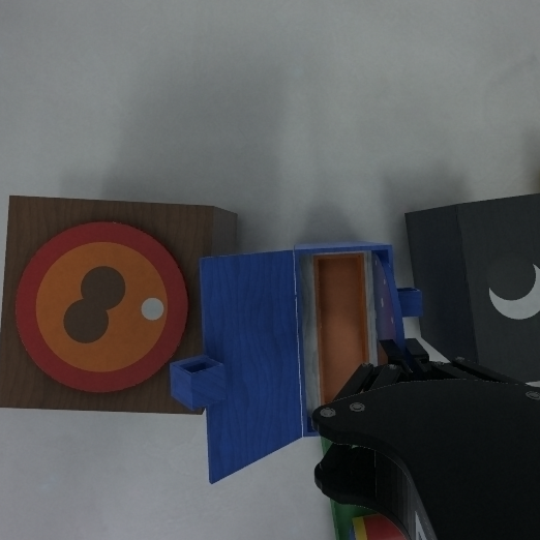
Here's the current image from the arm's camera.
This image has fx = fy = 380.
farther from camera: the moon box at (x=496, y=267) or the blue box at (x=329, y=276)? the blue box
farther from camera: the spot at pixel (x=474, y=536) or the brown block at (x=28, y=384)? the brown block at (x=28, y=384)
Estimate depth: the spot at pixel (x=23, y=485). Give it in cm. 34.0 centimetres
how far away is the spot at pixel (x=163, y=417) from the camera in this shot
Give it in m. 0.327 metres
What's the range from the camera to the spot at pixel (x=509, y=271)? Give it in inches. 7.8 inches
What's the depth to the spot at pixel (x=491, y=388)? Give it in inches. 5.3 inches
